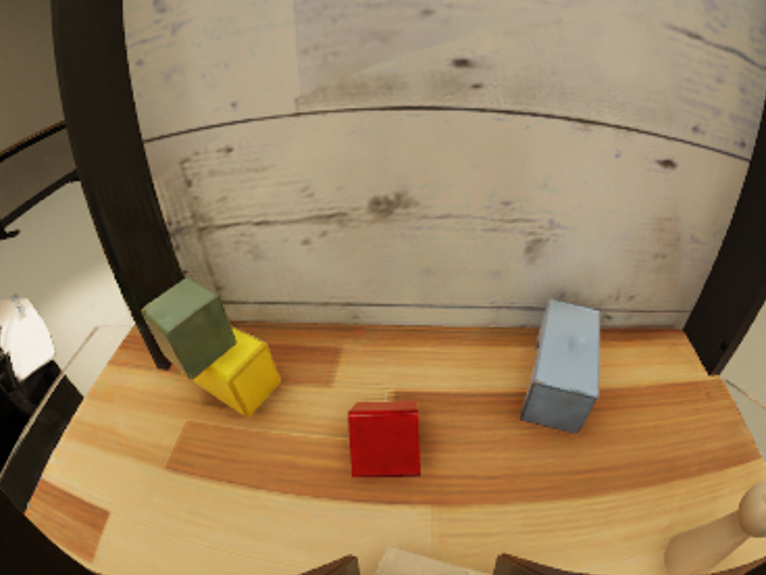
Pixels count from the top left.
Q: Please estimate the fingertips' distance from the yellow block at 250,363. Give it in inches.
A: about 4 inches
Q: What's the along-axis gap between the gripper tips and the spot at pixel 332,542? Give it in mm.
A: about 26 millimetres
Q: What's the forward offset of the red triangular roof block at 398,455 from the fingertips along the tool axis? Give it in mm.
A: about 55 millimetres
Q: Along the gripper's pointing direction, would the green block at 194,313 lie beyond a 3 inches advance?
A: no
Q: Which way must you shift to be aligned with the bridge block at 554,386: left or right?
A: right
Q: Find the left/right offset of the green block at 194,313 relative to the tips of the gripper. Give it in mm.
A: left: 94 millimetres
